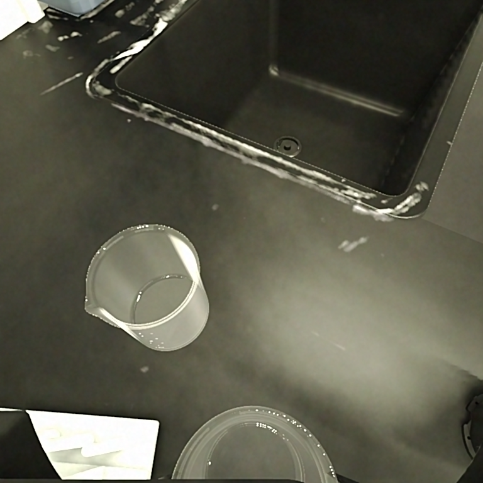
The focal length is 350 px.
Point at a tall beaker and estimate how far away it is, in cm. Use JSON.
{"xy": [138, 288], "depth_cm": 31.5}
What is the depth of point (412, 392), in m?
0.279
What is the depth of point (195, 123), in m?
0.425
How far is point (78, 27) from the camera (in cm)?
52.9
